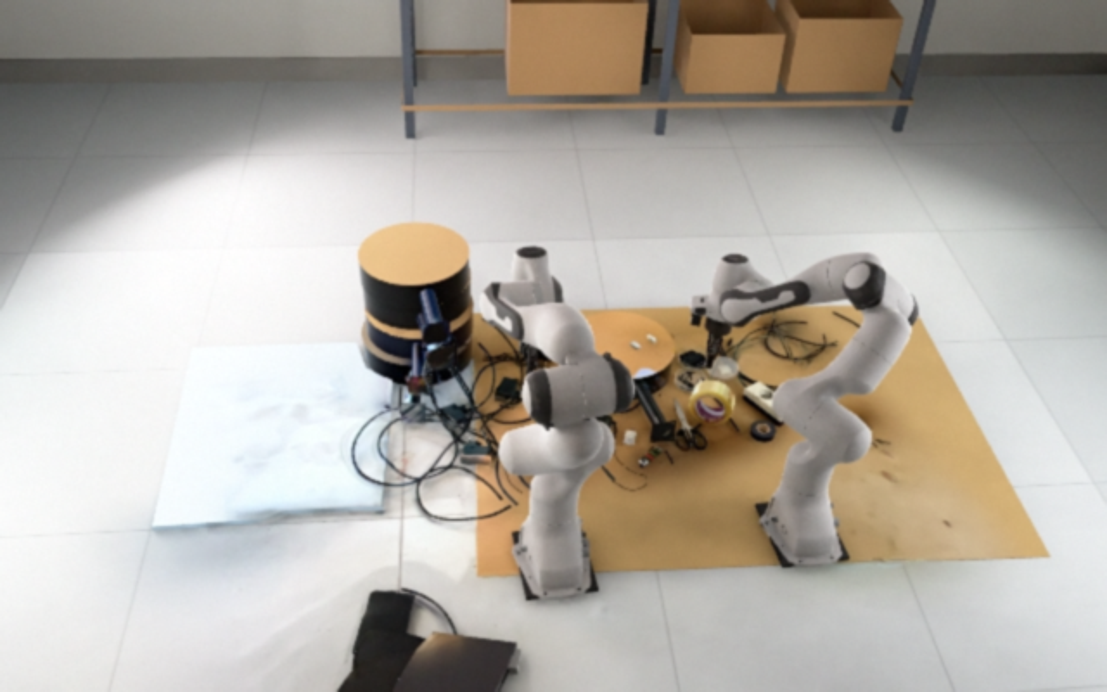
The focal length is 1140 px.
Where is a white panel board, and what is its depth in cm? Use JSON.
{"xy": [310, 402], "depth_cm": 308.0}
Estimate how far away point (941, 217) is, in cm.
399.0
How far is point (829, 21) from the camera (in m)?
4.207
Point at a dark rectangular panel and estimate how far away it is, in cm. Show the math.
Location: (412, 663)
Endpoints: (355, 640), (504, 640)
Span in pixels = 504 - 355 = 149 px
Real span ≈ 32.8 cm
Distance from the camera = focal length * real span / span in pixels = 1140 * 32.8 / 149 = 251.0 cm
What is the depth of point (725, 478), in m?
2.940
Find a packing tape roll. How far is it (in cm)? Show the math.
Location: (713, 388)
Endpoints: (704, 423), (719, 380)
Span in pixels = sqrt((719 - 704)^2 + (423 - 380)^2) = 46 px
Real span ≈ 12.8 cm
Distance from the camera = focal length * real span / span in pixels = 1140 * 12.8 / 46 = 317.2 cm
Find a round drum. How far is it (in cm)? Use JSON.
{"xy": [417, 386], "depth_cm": 298.0}
